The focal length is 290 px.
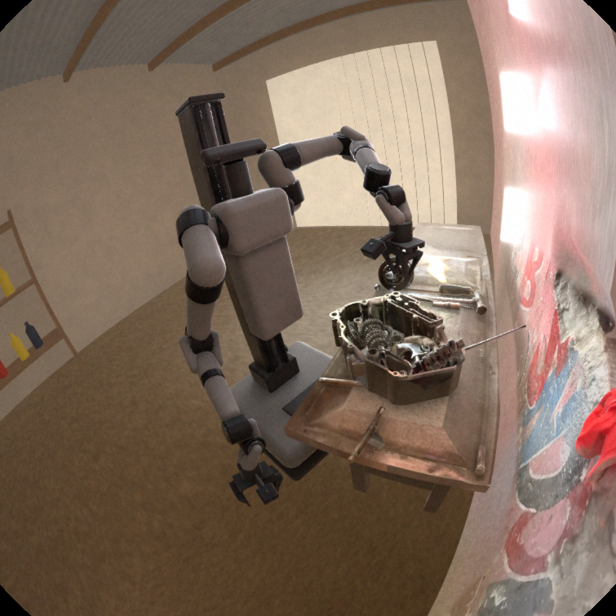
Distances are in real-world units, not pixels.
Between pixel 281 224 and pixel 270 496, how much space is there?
0.670 meters

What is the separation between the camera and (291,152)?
2.313 ft

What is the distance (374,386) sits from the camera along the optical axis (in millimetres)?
561

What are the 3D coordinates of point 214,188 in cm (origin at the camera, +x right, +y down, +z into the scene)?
(-25.4, -32.3, 69.8)

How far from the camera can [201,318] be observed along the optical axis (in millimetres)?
668

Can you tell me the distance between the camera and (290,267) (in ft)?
2.662

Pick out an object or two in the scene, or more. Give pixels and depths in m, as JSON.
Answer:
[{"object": "red cloth", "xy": [604, 428], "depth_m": 0.167}, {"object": "brown metallic rod", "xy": [367, 439], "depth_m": 0.471}, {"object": "dark gear shaft", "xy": [375, 330], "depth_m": 0.618}]

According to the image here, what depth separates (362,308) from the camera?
2.319 feet

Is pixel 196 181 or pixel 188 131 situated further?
pixel 196 181

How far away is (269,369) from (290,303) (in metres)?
0.321

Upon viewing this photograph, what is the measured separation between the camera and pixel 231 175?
63.5 cm

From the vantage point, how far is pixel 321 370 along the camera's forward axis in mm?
1129

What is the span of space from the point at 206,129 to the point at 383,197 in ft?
1.661

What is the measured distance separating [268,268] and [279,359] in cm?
41.2

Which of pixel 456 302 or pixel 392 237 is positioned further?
pixel 456 302

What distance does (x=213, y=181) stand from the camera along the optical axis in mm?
689

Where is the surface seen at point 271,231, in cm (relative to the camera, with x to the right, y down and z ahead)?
(-9.2, -19.3, 69.5)

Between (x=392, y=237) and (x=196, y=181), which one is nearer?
(x=392, y=237)
